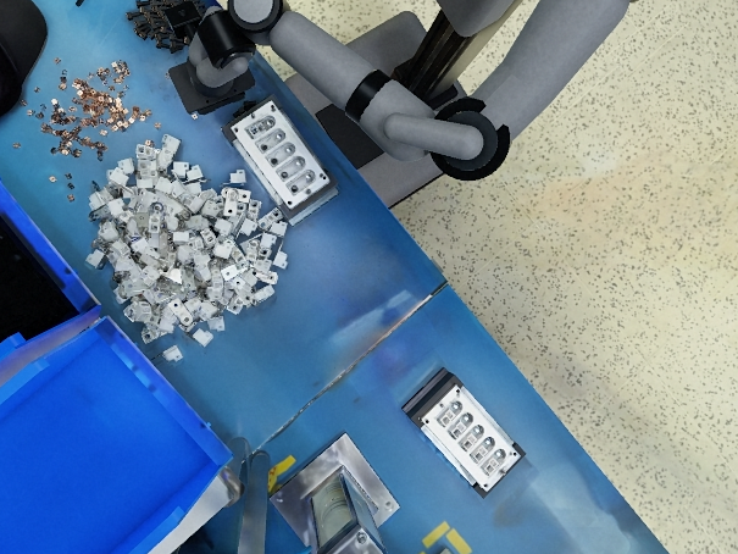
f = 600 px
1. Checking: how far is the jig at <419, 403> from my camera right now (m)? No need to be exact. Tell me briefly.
Maybe 1.00 m.
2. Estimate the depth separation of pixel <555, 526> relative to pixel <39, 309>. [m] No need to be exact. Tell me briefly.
Just about 0.42 m.
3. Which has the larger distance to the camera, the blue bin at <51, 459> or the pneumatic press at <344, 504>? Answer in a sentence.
The pneumatic press is the more distant one.
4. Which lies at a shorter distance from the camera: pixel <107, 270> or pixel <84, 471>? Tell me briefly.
Pixel <84, 471>.
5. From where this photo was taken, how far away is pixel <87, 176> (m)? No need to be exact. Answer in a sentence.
The camera is 0.95 m from pixel <87, 176>.
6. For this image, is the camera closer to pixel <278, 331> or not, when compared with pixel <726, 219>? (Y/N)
Y
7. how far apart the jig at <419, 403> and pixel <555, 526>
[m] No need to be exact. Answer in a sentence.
They're about 0.33 m apart.
